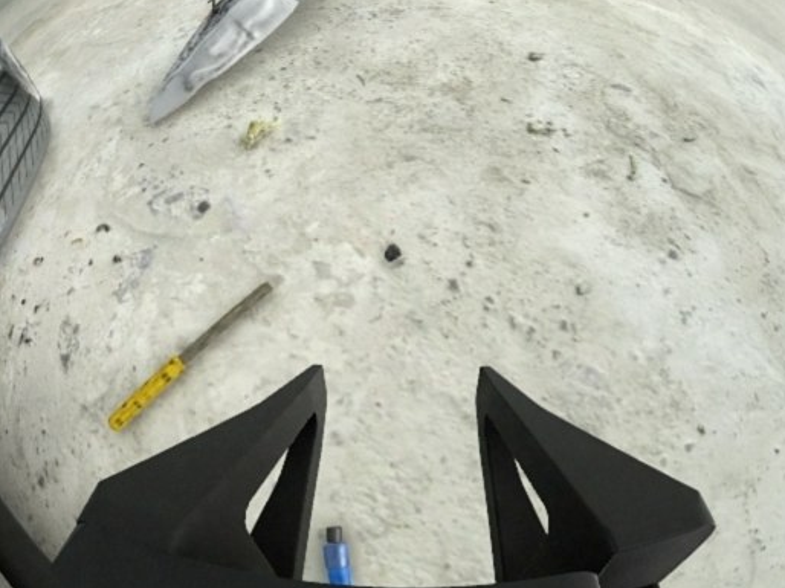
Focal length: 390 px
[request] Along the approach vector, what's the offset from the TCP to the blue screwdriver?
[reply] Around 46 mm to go.
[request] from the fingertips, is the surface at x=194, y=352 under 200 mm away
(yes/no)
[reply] no
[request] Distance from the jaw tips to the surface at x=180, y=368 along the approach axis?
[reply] The surface at x=180, y=368 is 174 mm ahead.
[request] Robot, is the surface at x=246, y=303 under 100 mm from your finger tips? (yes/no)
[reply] no
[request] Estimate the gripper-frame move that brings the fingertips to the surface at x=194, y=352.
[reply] In the gripper's own frame, the offset from the fingertips to the surface at x=194, y=352 is 207 mm to the left, 137 mm down and 189 mm forward.
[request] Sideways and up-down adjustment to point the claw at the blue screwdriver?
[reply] Slide 51 mm to the left and 244 mm down.
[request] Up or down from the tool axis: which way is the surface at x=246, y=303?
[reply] In the gripper's frame, the vertical direction toward the surface at x=246, y=303 is down.
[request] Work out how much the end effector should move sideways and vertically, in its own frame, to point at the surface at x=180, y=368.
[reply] The sideways and vertical offset from the gripper's axis to the surface at x=180, y=368 is 220 mm to the left and 147 mm down.
